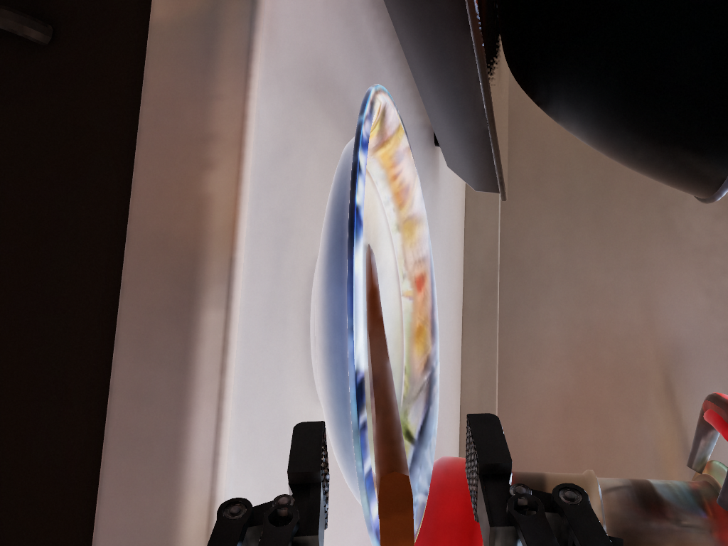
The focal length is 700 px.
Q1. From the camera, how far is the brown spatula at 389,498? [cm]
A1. 14

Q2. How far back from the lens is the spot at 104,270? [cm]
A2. 23

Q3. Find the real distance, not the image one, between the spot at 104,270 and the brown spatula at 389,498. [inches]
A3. 5

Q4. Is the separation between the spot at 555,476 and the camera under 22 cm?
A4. no

